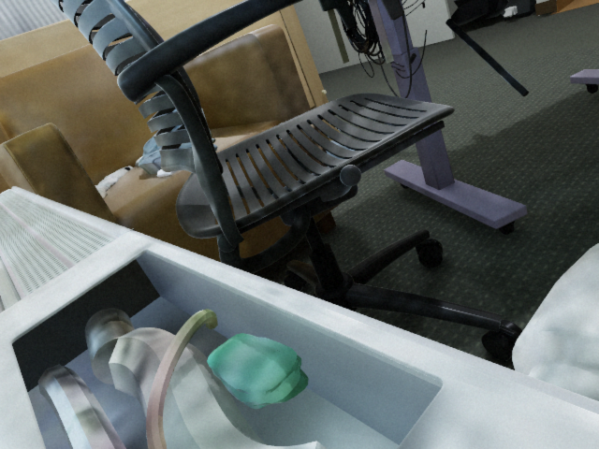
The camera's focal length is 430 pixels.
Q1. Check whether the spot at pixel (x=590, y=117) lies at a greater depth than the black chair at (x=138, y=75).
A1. yep

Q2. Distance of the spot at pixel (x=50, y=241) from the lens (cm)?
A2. 36.2

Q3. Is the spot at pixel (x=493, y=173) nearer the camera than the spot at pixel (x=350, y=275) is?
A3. nope

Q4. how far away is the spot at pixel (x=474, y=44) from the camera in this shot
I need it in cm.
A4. 106.7

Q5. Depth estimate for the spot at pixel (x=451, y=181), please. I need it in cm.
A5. 129.1

